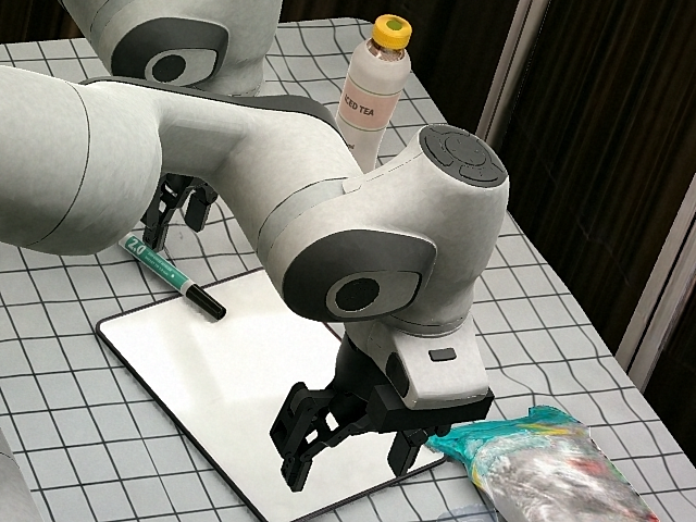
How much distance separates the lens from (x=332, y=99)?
9.399 ft

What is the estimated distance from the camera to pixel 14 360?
242.0cm

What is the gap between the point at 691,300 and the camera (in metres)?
2.694

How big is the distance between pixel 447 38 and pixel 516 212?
228 mm

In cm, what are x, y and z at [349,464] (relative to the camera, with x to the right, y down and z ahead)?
(0.2, 19.5, 241.7)

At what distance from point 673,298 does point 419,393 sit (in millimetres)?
934

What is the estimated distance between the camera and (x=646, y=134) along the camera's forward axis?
273.9 cm

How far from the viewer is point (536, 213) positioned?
299.4 centimetres

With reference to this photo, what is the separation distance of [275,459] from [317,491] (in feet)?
0.170

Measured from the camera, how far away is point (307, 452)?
1.928m

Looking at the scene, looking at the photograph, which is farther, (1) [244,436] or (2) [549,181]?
(2) [549,181]

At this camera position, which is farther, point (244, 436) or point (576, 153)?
point (576, 153)

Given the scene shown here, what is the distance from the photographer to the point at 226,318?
2.531 m

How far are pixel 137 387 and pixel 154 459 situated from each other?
9.5 cm

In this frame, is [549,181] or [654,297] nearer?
[654,297]

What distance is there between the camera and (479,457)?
95.48 inches

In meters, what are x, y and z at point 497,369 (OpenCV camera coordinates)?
(0.153, 0.111, 2.585)
